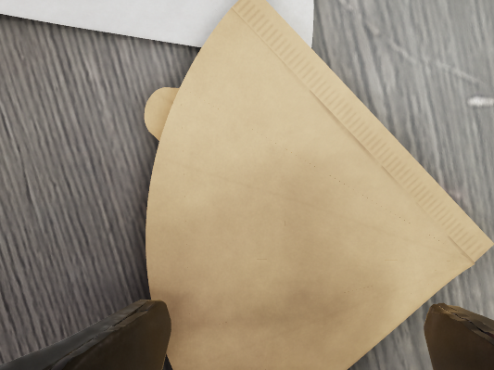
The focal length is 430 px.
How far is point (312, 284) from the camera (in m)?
0.148
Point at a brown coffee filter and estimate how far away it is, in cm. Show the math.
Pixel: (243, 261)
Edges: (145, 105), (372, 347)
Apparent span = √((372 - 145)² + (347 - 105)²) = 332 px
Real span ≈ 11.4 cm
Distance = focal length · real span / apparent span = 430 · 11.4 / 332 = 14.8 cm
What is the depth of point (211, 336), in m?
0.147
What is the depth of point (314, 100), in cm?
14.1
